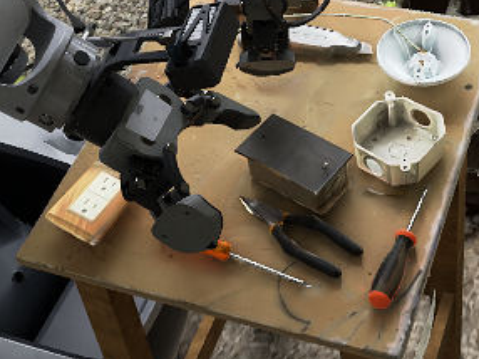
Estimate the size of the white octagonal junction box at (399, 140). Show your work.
True span ≈ 9.7 cm
Endpoints: (358, 117), (436, 161)
Span in the image = √((436 - 358)² + (161 - 117)²) = 90 px
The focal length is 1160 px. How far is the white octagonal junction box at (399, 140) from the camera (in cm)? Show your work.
Depth = focal length · true span / span in the image = 1160 · 9.7 / 90 = 125.0 cm
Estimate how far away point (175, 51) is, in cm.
80.7
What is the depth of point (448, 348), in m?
1.801
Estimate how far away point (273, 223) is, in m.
1.206
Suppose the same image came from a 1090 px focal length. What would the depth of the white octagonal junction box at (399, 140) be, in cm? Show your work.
Depth = focal length · true span / span in the image = 1090 · 9.7 / 90 = 117.5 cm
